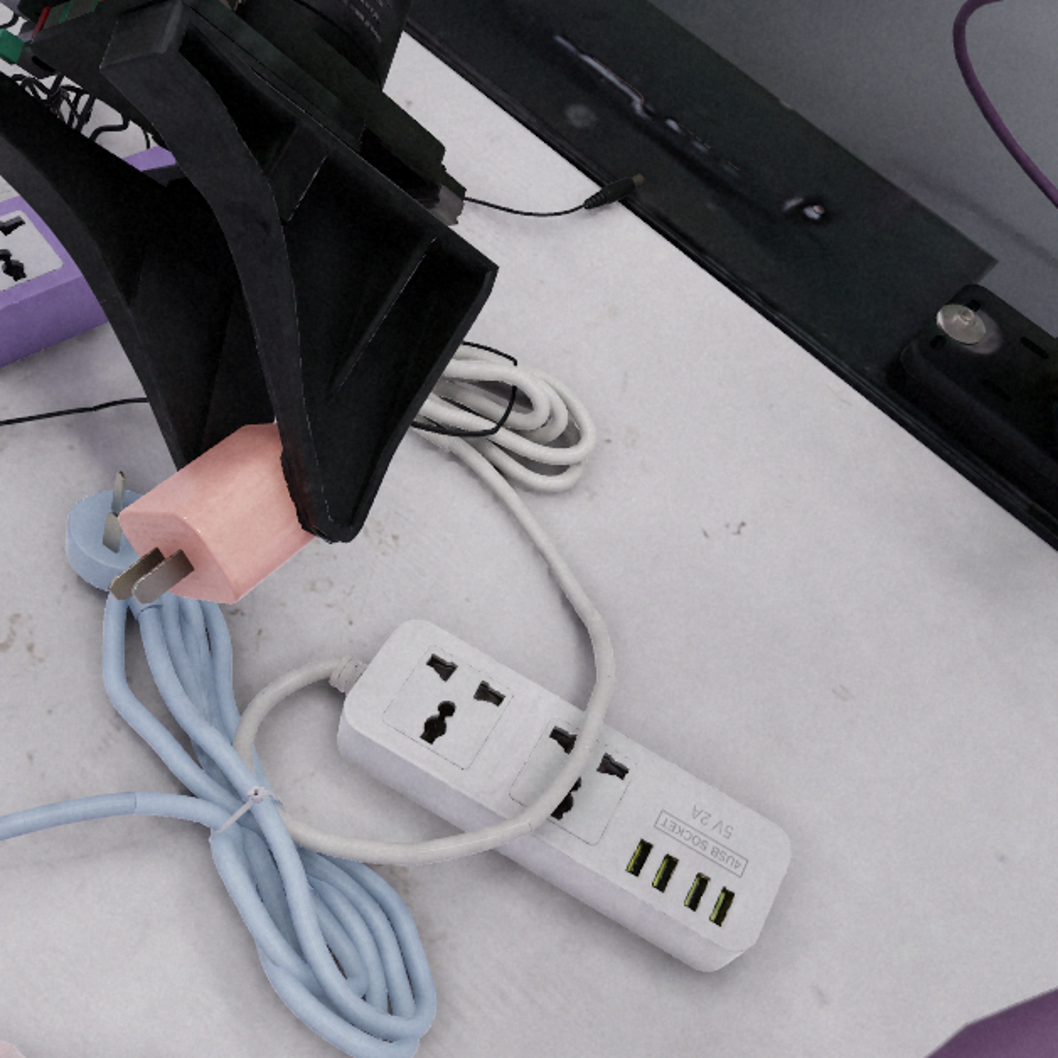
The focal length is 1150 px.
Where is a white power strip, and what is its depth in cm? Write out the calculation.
Pixel: (639, 865)
Edge pixels: (610, 917), (695, 776)
Size in the image = √((695 - 610)² + (917 - 776)²) = 165 px
True size ≈ 5.6 cm
Depth = focal length × true size / size in the image = 1150 × 5.6 / 165 = 39.0 cm
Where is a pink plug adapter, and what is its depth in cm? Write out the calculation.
Pixel: (203, 543)
Edge pixels: (117, 599), (285, 482)
Size in the image = √((285 - 117)² + (599 - 482)²) = 205 px
True size ≈ 5.1 cm
Depth = focal length × true size / size in the image = 1150 × 5.1 / 205 = 28.6 cm
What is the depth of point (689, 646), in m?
0.463
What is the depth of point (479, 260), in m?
0.286
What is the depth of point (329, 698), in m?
0.419
